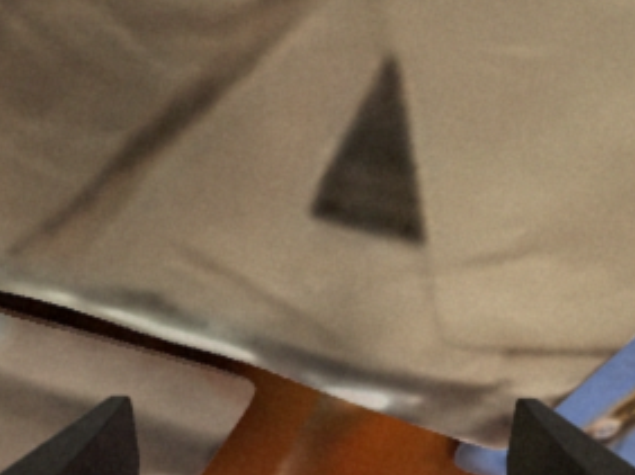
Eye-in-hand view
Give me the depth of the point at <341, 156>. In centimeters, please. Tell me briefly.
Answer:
16.8 cm or so.
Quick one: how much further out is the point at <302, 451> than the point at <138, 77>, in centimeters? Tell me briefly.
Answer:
Around 13.9 cm, I think.
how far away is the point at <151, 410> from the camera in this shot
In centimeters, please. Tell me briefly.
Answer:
That's 23.7 cm.
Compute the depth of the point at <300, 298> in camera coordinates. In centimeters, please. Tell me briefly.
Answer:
Its depth is about 19.1 cm.
